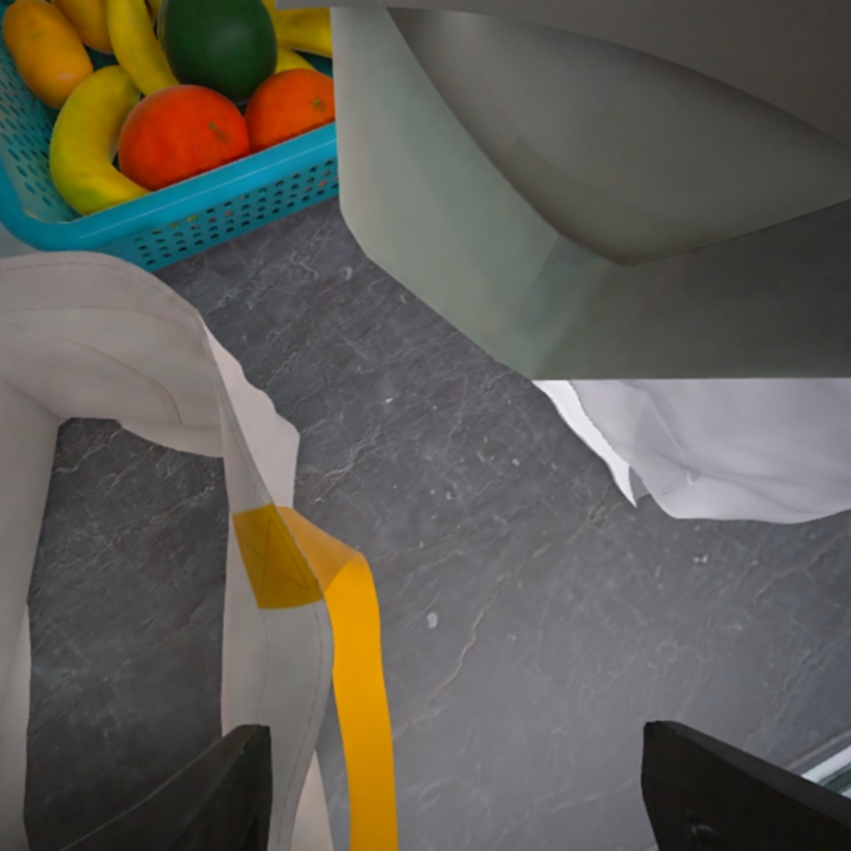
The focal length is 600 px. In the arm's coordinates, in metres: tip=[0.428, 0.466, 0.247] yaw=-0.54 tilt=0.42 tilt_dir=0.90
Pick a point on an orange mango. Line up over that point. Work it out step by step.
Orange mango: at (40, 57)
Going straight down, the gripper lands at: (373, 655)
Error right in the image ≈ -0.200 m
Error up in the image ≈ 0.341 m
Image right, in the arm's axes = (cos(yaw), sin(yaw)) = (cos(-0.54), sin(-0.54)) = (0.858, -0.514)
Image up, in the arm's axes = (-sin(yaw), cos(yaw)) = (0.514, 0.858)
Move = error right * image right + error up * image up = -0.200 * (0.858, -0.514) + 0.341 * (0.514, 0.858) = (0.004, 0.395) m
Target = tip + move = (0.428, 0.466) + (0.004, 0.395) = (0.432, 0.861) m
Distance to move = sqrt(0.004^2 + 0.395^2) = 0.395 m
Lined up already (within 0.02 m)? 0.395 >= 0.02, so no
